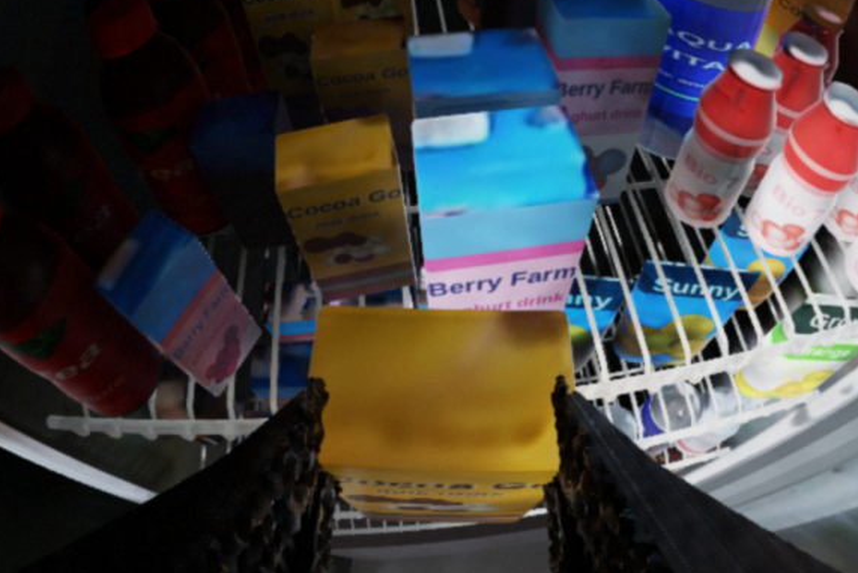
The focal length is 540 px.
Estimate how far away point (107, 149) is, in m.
0.293
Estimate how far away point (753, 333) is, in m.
0.477
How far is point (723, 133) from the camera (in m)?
0.220
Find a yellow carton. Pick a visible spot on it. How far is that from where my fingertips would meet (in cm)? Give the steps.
Where the fingertips would meet: pixel (440, 405), depth ≈ 9.8 cm
Yellow carton: pixel (368, 221), depth ≈ 21.1 cm
Ahead = object depth − fingertip depth = 21.1 − 9.8 = 11.3 cm
Right of the fingertips ≈ -3.1 cm
Down from the fingertips ≈ -3.4 cm
Straight-line distance = √(ahead² + right² + down²) = √(11.3² + (-3.1)² + (-3.4)²) = 12.2 cm
